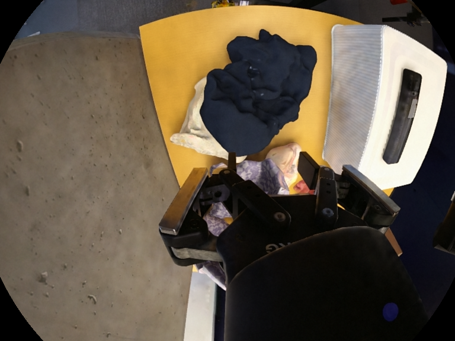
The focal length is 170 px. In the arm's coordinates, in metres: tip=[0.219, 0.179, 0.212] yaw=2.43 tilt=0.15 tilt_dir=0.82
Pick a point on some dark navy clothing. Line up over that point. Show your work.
Dark navy clothing: at (285, 76)
Spot straight below the gripper: (254, 118)
Error right in the picture ≈ 0.057 m
Error up in the picture ≈ 0.067 m
Picture right, in the arm's axes = (cos(yaw), sin(yaw)) = (cos(2.43), sin(2.43)) = (-0.757, 0.653)
Picture up, in the arm's axes = (-sin(yaw), cos(yaw)) = (-0.653, -0.757)
Move = error right * picture right + error up * picture up = 0.057 * (-0.757, 0.653) + 0.067 * (-0.653, -0.757) = (-0.087, -0.013) m
Goal = tip + move = (0.219, 0.179) + (-0.087, -0.013) = (0.132, 0.166) m
Distance to move = sqrt((-0.087)^2 + (-0.013)^2) = 0.088 m
Lined up before moving (within 0.02 m)? 0.088 >= 0.02, so no
